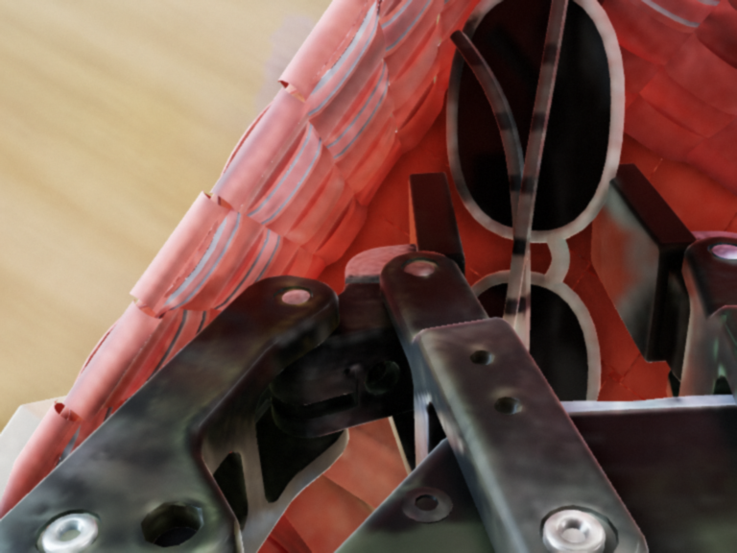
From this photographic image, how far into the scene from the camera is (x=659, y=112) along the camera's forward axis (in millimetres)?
180

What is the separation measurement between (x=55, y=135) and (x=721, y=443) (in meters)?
0.17

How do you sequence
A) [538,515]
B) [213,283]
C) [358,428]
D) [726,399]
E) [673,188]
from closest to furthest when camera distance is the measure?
[538,515]
[726,399]
[213,283]
[358,428]
[673,188]

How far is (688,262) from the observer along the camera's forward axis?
12.5cm

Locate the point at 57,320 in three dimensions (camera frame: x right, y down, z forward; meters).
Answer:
(-0.073, 0.010, 0.202)

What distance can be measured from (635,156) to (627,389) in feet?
0.17

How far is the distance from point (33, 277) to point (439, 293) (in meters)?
0.12

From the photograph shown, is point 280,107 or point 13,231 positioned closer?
point 280,107

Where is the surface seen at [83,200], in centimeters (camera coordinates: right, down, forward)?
(-6.7, -1.8, 20.2)

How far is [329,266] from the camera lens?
0.19 metres

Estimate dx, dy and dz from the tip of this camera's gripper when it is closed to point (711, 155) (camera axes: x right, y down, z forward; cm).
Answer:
(4.1, -1.3, 0.8)

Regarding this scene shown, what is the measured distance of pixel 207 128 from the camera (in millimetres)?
200

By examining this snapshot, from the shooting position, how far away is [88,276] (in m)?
0.20

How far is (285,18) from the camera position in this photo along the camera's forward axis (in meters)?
0.20

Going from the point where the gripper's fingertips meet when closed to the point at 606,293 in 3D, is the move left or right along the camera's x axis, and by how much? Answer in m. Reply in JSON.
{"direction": "right", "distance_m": 0.022}

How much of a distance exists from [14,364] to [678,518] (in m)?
0.16

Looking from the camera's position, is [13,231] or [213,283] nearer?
[213,283]

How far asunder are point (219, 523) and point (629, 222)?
94 mm

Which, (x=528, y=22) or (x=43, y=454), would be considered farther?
(x=528, y=22)

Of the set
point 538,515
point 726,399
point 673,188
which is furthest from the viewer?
point 673,188

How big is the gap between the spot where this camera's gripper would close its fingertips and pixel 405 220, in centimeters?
3.0

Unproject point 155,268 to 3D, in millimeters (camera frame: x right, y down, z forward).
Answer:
(-27, -1, 110)

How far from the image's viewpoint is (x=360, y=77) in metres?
0.13

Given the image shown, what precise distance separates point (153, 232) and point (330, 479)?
2.95 inches

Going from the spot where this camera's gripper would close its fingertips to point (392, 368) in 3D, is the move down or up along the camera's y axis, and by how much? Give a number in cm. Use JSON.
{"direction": "down", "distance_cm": 2.6}

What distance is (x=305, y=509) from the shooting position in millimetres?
168

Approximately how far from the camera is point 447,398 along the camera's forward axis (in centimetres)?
9.2
